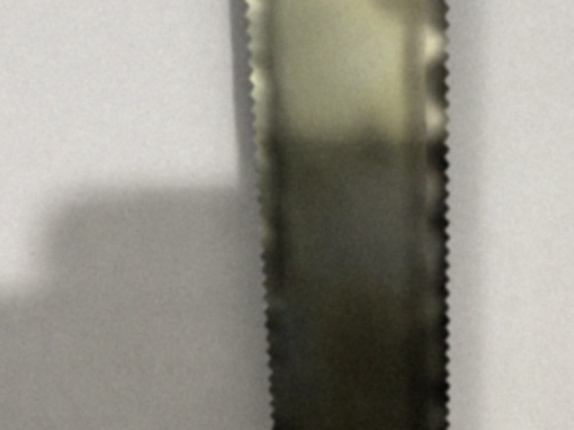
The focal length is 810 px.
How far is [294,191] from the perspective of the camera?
0.080 m

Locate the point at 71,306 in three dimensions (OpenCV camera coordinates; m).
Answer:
(-0.028, 0.012, 0.107)

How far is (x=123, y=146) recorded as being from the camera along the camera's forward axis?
10.2cm

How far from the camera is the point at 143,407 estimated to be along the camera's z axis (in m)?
0.109

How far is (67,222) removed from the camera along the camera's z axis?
10.5 cm

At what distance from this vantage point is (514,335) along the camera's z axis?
0.102 m

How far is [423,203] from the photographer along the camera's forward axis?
7.9cm

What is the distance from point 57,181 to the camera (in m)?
0.104

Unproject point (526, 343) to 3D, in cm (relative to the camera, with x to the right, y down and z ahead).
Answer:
(3.1, 1.7, 10.2)

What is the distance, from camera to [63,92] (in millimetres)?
102

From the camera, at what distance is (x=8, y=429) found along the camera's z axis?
11.1 centimetres

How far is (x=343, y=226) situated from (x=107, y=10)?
4.1cm

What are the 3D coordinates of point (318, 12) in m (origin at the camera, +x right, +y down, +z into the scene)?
(0.003, -0.019, 0.077)
